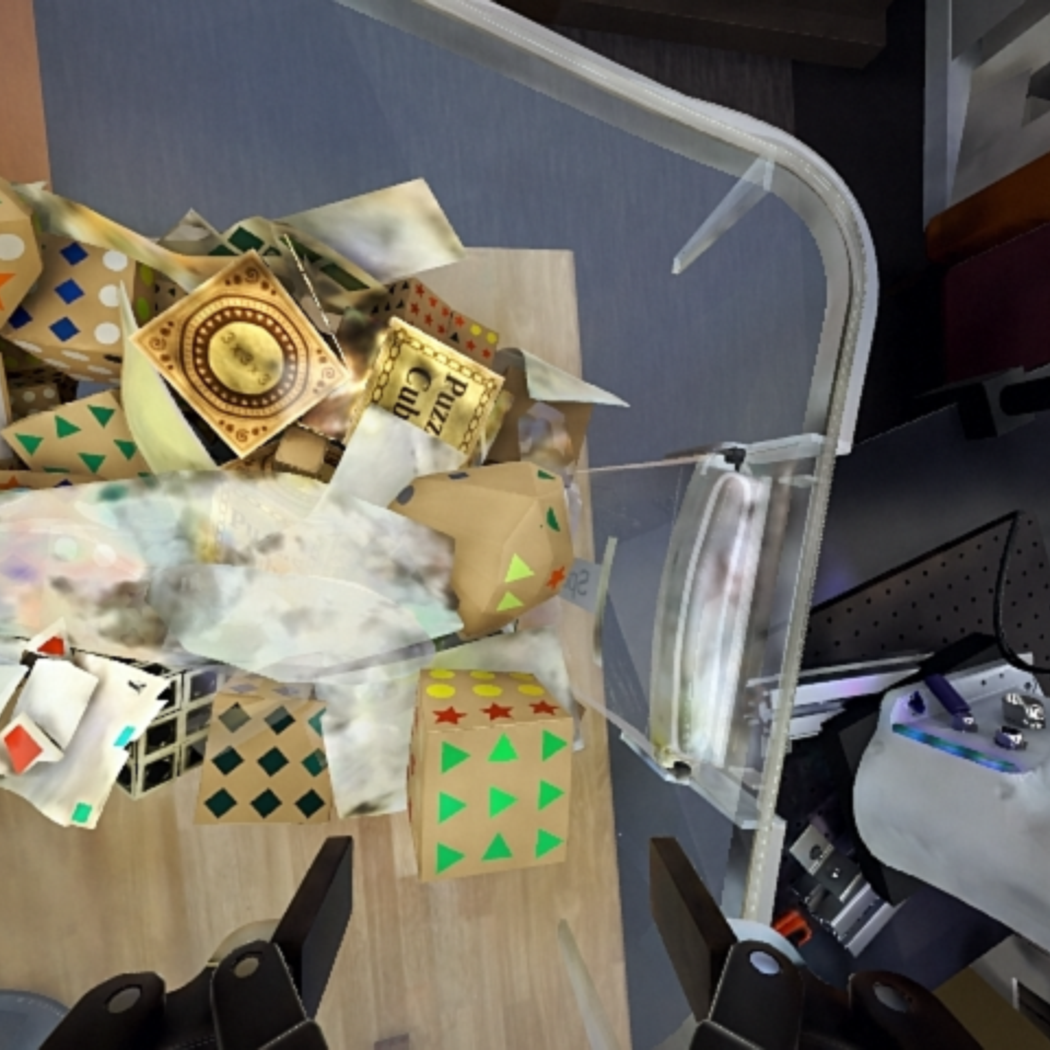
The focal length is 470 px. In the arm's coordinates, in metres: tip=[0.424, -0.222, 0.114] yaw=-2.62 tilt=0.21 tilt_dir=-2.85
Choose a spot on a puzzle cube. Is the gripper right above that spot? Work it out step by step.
Puzzle cube: at (499, 738)
Where the gripper would land: (485, 796)
Error right in the image ≈ 0.005 m
Error up in the image ≈ 0.021 m
Image right, in the arm's axes = (cos(yaw), sin(yaw)) = (cos(-2.62), sin(-2.62)) = (-0.867, -0.498)
Image up, in the arm's axes = (-sin(yaw), cos(yaw)) = (0.498, -0.867)
Move = error right × image right + error up × image up = 0.005 × (-0.867, -0.498) + 0.021 × (0.498, -0.867) = (0.006, -0.021) m
New position = tip + move = (0.424, -0.222) + (0.006, -0.021) = (0.430, -0.243) m
Length of the move = √(0.006² + (-0.021)²) = 0.022 m
Lined up (within 0.02 m)? 0.022 ≥ 0.02, so no
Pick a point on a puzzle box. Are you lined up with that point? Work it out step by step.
Puzzle box: at (202, 346)
Where the gripper would land: (485, 796)
Error right in the image ≈ -0.105 m
Error up in the image ≈ 0.166 m
Image right, in the arm's axes = (cos(yaw), sin(yaw)) = (cos(-2.62), sin(-2.62)) = (-0.867, -0.498)
Image up, in the arm's axes = (-sin(yaw), cos(yaw)) = (0.498, -0.867)
Move = error right × image right + error up × image up = -0.105 × (-0.867, -0.498) + 0.166 × (0.498, -0.867) = (0.174, -0.092) m
New position = tip + move = (0.424, -0.222) + (0.174, -0.092) = (0.598, -0.314) m
Length of the move = √(0.174² + (-0.092)²) = 0.197 m
Lined up (within 0.02 m)? 0.197 ≥ 0.02, so no
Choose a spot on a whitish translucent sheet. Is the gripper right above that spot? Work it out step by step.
Whitish translucent sheet: at (204, 607)
Where the gripper would land: (485, 796)
Error right in the image ≈ -0.108 m
Error up in the image ≈ 0.063 m
Image right, in the arm's axes = (cos(yaw), sin(yaw)) = (cos(-2.62), sin(-2.62)) = (-0.867, -0.498)
Image up, in the arm's axes = (-sin(yaw), cos(yaw)) = (0.498, -0.867)
Move = error right × image right + error up × image up = -0.108 × (-0.867, -0.498) + 0.063 × (0.498, -0.867) = (0.125, -0.001) m
New position = tip + move = (0.424, -0.222) + (0.125, -0.001) = (0.549, -0.223) m
Length of the move = √(0.125² + (-0.001)²) = 0.125 m
Lined up (within 0.02 m)? 0.125 ≥ 0.02, so no
